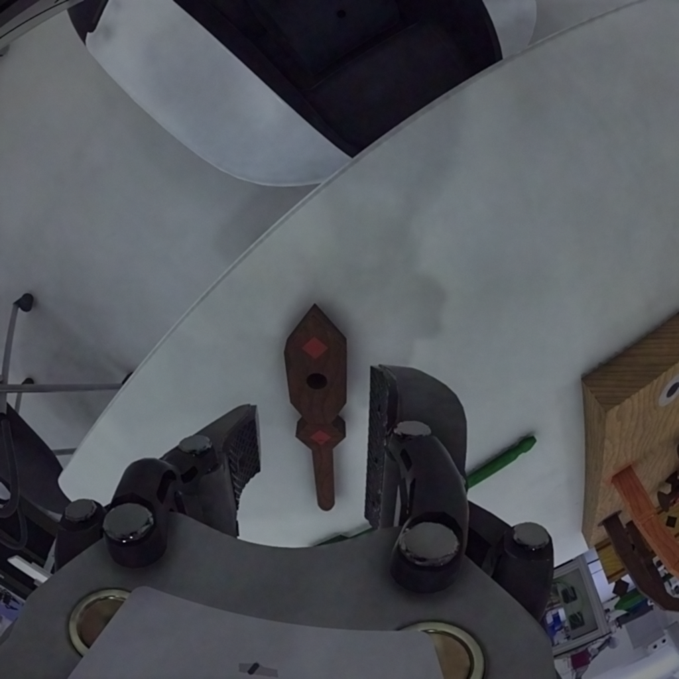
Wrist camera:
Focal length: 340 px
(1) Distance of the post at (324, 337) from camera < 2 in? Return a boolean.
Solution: false
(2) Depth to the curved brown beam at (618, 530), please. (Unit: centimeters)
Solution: 19.2 cm
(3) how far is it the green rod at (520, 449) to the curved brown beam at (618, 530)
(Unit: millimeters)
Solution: 181 mm
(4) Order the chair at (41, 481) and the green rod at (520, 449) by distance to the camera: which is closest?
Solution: the green rod
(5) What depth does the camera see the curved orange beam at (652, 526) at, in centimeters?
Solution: 11.8 cm
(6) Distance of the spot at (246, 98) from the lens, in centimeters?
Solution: 31.8 cm
